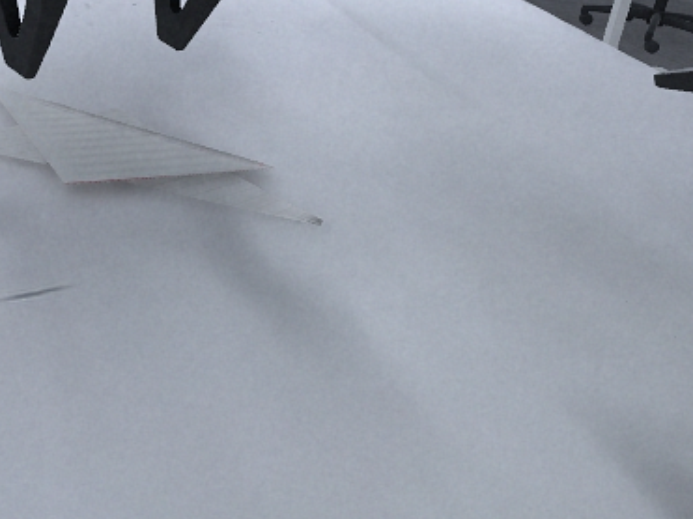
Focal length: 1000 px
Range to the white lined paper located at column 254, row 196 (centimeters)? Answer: 39.0
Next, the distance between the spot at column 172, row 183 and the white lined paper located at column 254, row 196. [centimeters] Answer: 3.3
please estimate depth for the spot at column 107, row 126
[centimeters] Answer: 42.3
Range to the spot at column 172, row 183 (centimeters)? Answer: 38.8
